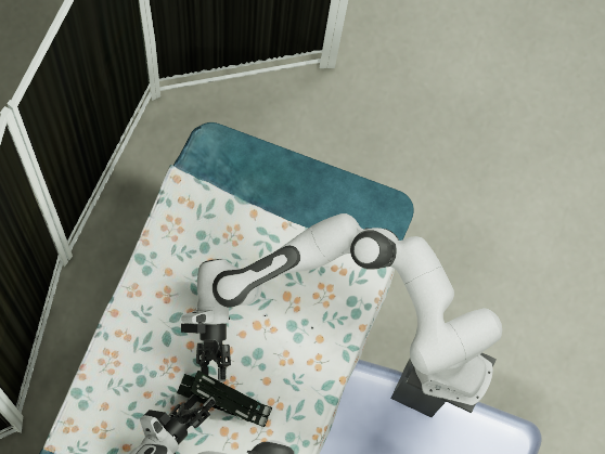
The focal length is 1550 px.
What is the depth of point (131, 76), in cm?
493.5
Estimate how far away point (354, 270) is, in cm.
450.2
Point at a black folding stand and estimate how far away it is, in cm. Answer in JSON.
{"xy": [224, 392], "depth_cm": 435.7}
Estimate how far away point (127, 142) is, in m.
5.302
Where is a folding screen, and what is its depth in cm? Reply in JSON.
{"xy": [107, 52], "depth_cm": 450.2}
